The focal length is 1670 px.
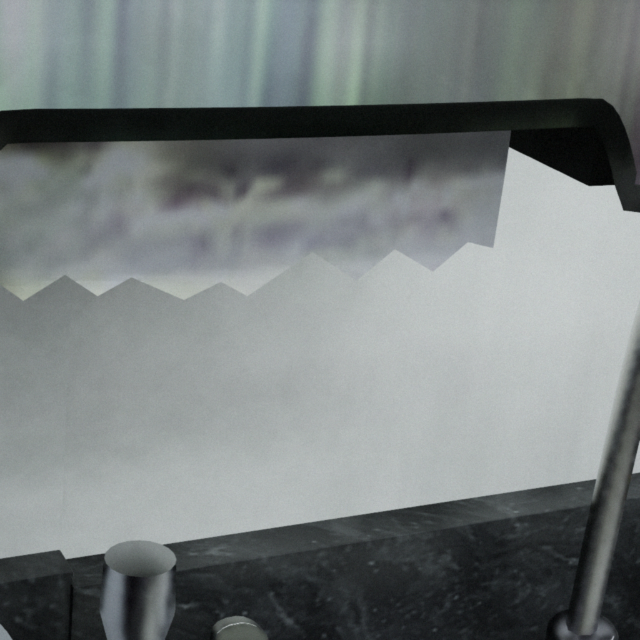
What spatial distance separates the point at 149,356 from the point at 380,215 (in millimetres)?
184

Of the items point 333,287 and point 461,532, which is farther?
point 461,532

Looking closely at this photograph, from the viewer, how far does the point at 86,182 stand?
51.6 centimetres

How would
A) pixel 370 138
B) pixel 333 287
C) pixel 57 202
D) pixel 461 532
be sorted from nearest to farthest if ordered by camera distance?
1. pixel 57 202
2. pixel 370 138
3. pixel 333 287
4. pixel 461 532

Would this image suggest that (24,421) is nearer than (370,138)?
No

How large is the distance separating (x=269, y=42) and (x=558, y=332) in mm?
395

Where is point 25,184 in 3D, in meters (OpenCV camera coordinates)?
(-0.089, -0.041, 0.507)

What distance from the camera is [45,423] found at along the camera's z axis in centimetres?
70.8

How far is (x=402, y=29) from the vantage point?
46.5 centimetres

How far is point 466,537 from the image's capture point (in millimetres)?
807

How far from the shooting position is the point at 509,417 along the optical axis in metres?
0.820

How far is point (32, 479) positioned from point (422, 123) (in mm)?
308

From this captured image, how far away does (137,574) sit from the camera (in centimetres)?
64.0

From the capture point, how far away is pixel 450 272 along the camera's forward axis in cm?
77.1

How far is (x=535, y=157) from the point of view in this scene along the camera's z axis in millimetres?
580

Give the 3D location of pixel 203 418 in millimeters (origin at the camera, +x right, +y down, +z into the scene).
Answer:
(-52, 44, 743)

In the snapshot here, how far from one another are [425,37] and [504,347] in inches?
13.80

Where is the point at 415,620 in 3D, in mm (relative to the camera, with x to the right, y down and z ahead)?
(46, 146, 813)

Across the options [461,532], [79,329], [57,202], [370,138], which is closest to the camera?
[57,202]

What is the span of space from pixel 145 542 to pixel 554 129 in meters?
0.232

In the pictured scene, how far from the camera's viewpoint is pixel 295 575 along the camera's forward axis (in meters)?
0.770

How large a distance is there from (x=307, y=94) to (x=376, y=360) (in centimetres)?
32.4

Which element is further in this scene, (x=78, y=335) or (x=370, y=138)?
(x=78, y=335)
